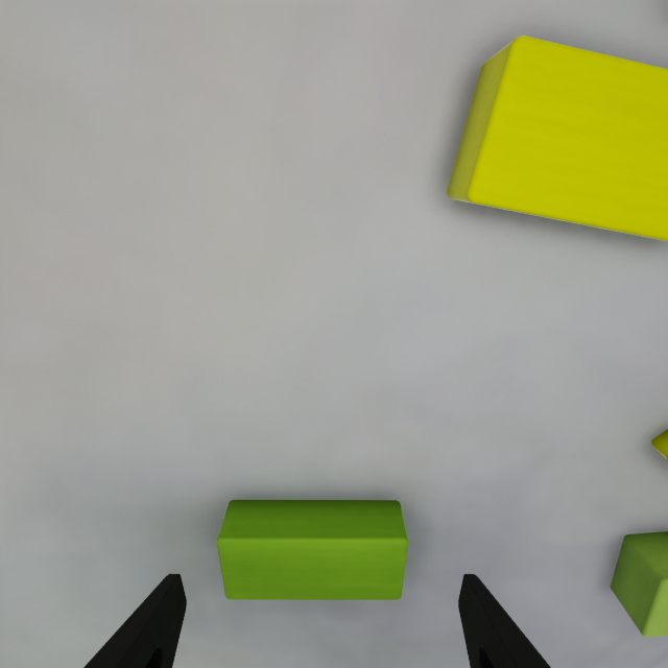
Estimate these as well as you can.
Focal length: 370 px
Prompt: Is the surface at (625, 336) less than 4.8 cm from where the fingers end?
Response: no

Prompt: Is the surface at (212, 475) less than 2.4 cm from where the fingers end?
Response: no

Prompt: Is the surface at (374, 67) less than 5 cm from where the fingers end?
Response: no

